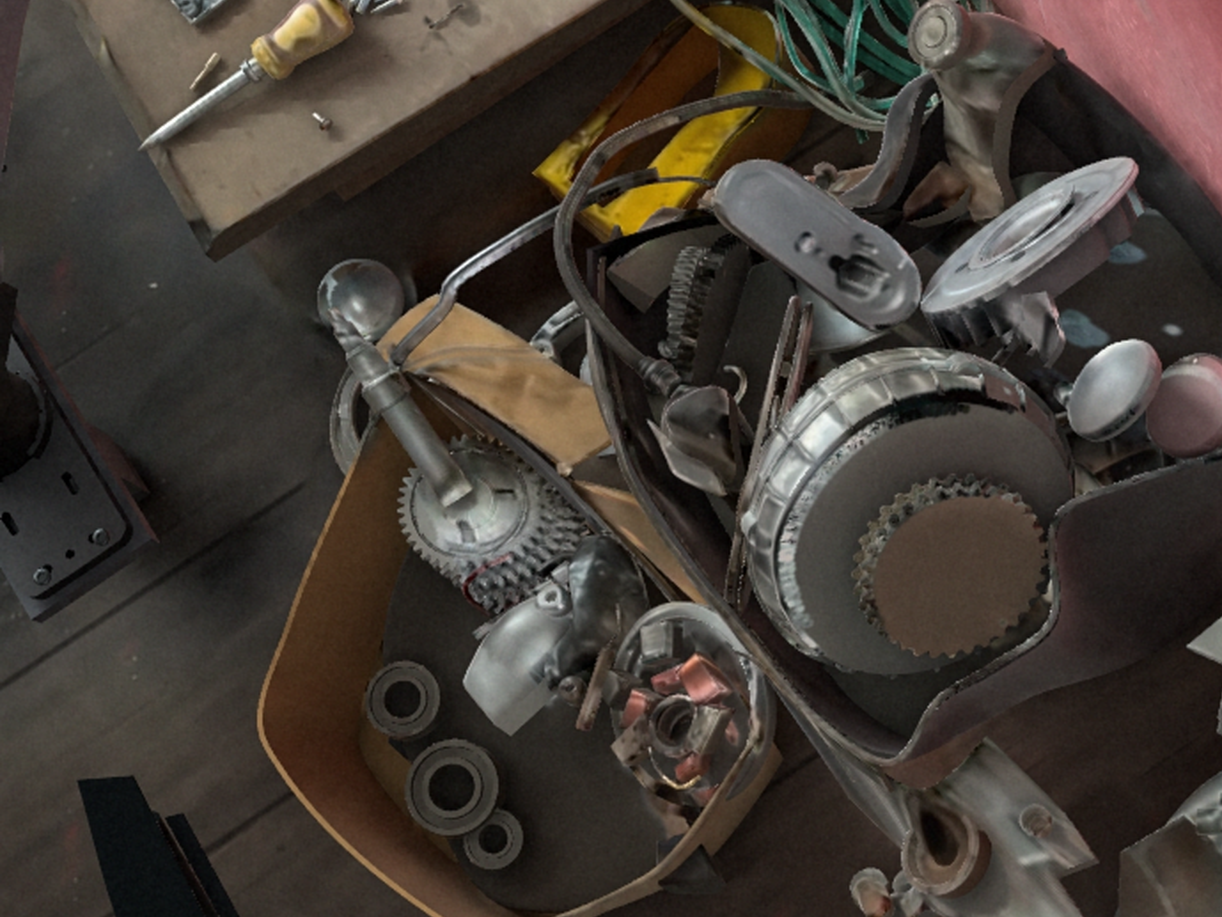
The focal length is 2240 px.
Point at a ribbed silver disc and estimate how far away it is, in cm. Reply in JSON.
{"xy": [933, 469], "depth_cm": 107.4}
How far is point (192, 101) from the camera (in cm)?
133.3
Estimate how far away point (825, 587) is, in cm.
108.7
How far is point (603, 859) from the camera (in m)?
1.267
